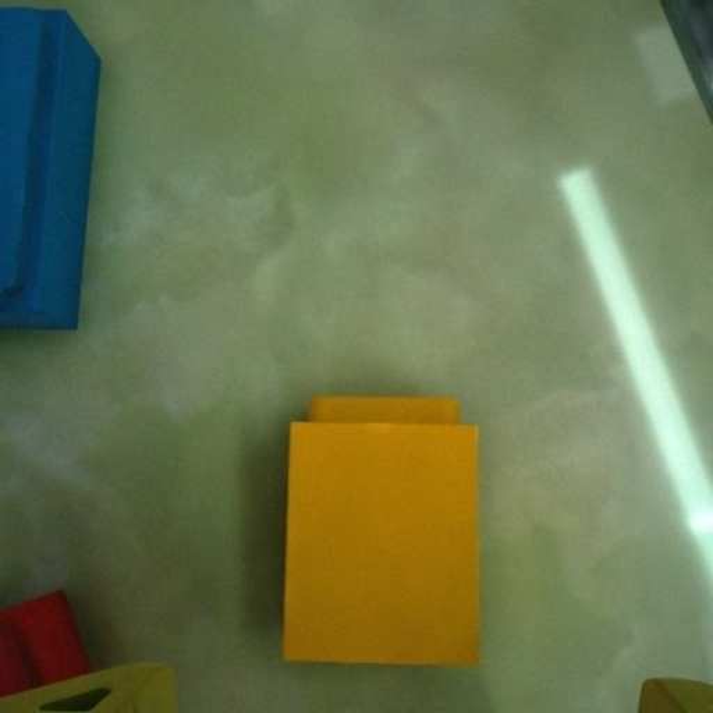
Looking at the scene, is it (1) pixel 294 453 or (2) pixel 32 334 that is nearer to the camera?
(1) pixel 294 453

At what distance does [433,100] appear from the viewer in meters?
0.17

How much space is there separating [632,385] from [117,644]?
0.389 feet

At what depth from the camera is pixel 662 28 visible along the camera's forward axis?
6.71 inches

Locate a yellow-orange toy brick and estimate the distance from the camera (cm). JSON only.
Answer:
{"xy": [405, 506], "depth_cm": 12.6}

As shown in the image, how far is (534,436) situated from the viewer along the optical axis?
0.16 metres

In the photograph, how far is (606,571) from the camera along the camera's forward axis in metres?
0.15

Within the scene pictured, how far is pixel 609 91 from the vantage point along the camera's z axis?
0.17 m

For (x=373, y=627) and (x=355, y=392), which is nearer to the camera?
(x=373, y=627)

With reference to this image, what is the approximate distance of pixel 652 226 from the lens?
164mm

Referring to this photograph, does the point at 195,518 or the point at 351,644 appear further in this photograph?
the point at 195,518

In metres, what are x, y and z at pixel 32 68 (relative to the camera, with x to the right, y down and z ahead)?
(-0.064, -0.056, 0.150)

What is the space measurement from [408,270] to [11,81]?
0.288ft

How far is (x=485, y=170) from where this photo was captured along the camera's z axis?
16.8 cm

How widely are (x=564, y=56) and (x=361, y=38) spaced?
4.6 cm

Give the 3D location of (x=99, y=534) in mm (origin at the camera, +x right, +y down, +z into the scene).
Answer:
(-54, 37, 160)

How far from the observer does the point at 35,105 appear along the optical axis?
150 mm

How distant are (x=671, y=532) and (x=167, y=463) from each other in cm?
10.4
